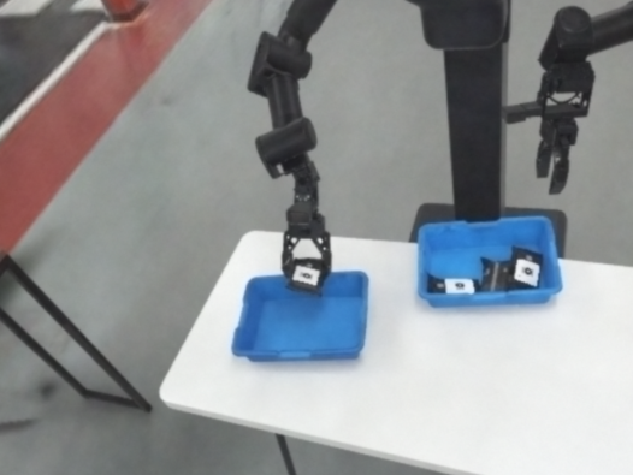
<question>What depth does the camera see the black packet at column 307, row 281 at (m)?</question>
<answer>About 1.35 metres from the camera.</answer>
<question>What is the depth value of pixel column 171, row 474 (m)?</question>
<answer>Roughly 2.11 metres.</answer>
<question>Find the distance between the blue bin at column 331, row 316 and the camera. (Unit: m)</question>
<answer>The camera is 1.48 metres from the blue bin at column 331, row 316.</answer>
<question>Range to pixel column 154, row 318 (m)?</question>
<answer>The camera is 2.67 metres from pixel column 154, row 318.</answer>
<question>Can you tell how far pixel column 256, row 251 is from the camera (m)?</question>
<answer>Depth: 1.70 metres.</answer>
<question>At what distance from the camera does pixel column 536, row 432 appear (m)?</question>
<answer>It's roughly 1.16 metres from the lens.</answer>
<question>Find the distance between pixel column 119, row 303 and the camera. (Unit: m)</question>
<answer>Depth: 2.78 metres.</answer>
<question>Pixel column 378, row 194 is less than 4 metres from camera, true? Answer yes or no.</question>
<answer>yes</answer>
